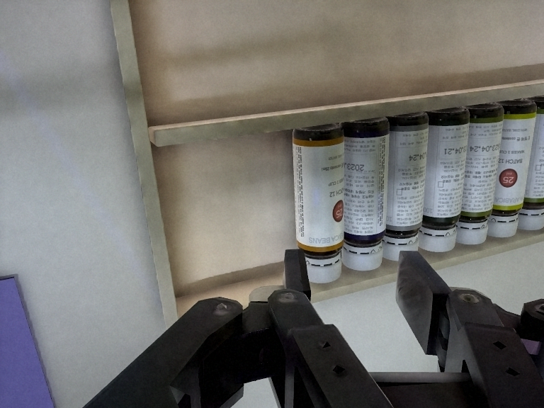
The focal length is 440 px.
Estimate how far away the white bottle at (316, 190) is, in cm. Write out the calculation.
Real size ≈ 2.4 cm
Endpoints: (294, 190), (344, 190)
Size in pixels = 344 − 294 = 50 px
Depth = focal length × real size / size in pixels = 440 × 2.4 / 50 = 21.1 cm
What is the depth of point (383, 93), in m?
0.227
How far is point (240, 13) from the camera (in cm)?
18.9
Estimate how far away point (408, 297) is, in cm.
15.1
